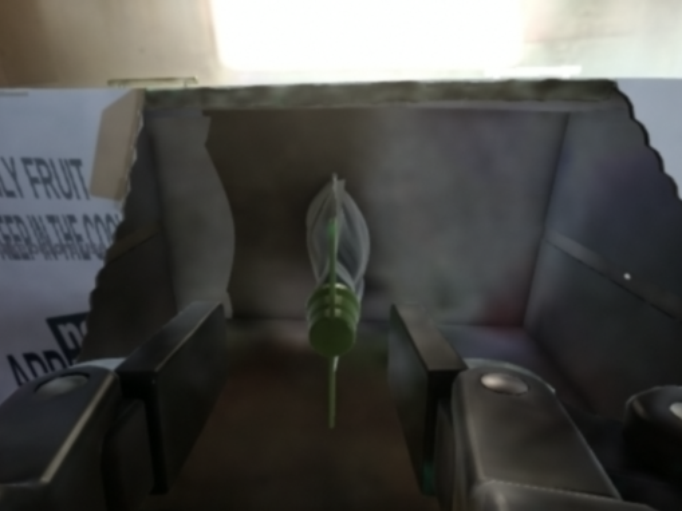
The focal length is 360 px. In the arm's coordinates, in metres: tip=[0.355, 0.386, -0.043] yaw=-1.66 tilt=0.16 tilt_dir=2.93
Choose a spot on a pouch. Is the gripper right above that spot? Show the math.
Pouch: at (327, 317)
Where the gripper would land: (312, 307)
Gap right in the picture ~ 0.005 m
Gap up in the picture ~ 0.001 m
Picture right, in the arm's axes = (cos(yaw), sin(yaw)) = (cos(-1.66), sin(-1.66)) = (-0.089, -0.996)
Picture up, in the arm's axes = (-sin(yaw), cos(yaw)) = (0.996, -0.089)
Move = gap right * picture right + gap up * picture up = 0.005 * (-0.089, -0.996) + 0.001 * (0.996, -0.089) = (0.001, -0.005) m
Target = tip + move = (0.355, 0.386) + (0.001, -0.005) = (0.356, 0.381) m
Length of the move = sqrt(0.001**2 + (-0.005)**2) = 0.005 m
Lined up (within 0.02 m)? 0.005 < 0.02, so yes
